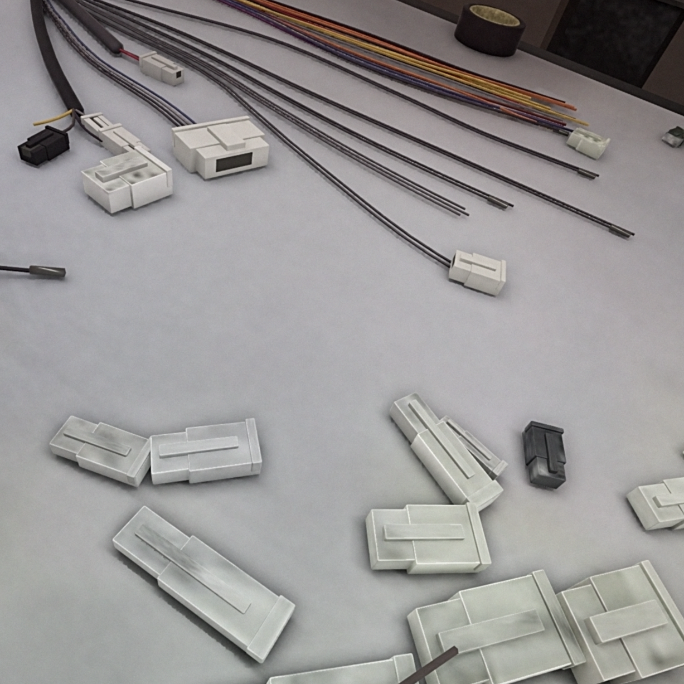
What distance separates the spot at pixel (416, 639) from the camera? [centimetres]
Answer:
10.4
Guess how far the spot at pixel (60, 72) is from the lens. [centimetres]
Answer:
21.9
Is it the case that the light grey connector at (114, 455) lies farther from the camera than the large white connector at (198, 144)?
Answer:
Nope
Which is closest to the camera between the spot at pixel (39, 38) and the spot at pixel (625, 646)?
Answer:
spot at pixel (625, 646)
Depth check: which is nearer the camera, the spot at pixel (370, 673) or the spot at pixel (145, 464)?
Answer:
spot at pixel (370, 673)
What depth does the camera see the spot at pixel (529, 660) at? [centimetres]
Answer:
10.2
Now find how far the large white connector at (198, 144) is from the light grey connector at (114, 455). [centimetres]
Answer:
13.1
